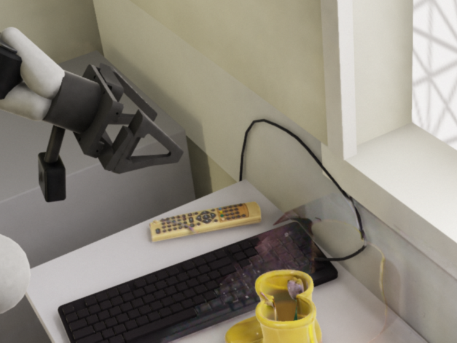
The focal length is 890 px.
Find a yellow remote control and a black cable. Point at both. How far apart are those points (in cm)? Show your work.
Yellow remote control: at (168, 231), depth ~ 152.2 cm
Black cable: at (288, 132), depth ~ 140.8 cm
Difference across the image ~ 25.3 cm
Depth difference = 152.2 - 140.8 = 11.4 cm
Straight-line distance = sqrt(difference across the image**2 + depth difference**2) = sqrt(25.3**2 + 11.4**2) = 27.7 cm
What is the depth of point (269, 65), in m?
1.395
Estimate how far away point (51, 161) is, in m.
0.941
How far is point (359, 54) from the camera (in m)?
1.229
